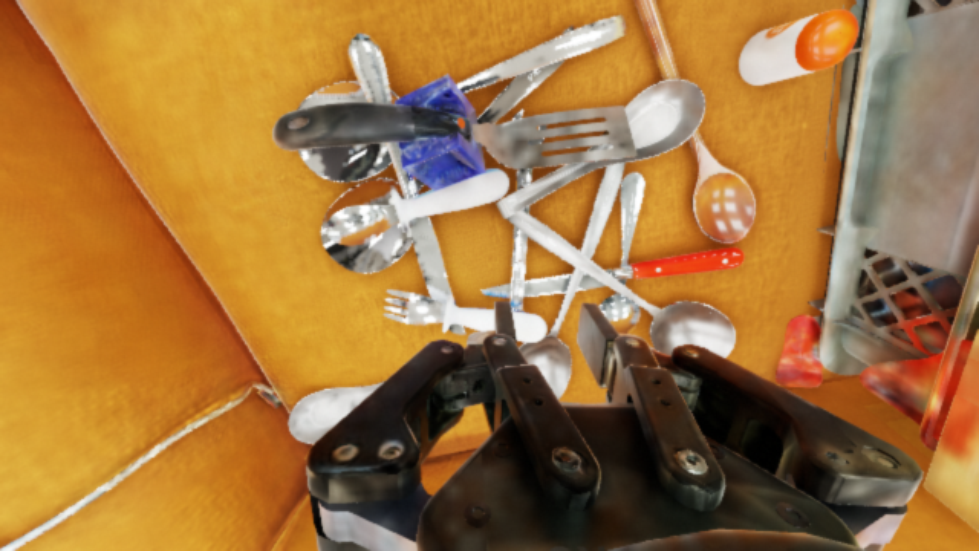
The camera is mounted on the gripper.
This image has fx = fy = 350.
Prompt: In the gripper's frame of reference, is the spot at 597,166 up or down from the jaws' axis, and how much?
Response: up 69 mm

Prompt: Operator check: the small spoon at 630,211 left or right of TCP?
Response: right

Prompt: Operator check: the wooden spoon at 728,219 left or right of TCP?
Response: right

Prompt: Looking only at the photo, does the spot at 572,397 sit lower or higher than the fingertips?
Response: lower

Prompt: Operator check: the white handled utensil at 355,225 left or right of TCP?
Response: left

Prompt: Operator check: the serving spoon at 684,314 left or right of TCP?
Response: right

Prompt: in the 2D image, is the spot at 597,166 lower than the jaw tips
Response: no

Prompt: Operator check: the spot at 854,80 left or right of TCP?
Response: right

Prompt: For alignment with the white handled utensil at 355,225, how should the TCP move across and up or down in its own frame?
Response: left 114 mm and up 32 mm

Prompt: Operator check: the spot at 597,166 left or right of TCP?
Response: right

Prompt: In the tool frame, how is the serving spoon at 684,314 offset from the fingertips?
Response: right 149 mm, down 57 mm and forward 126 mm

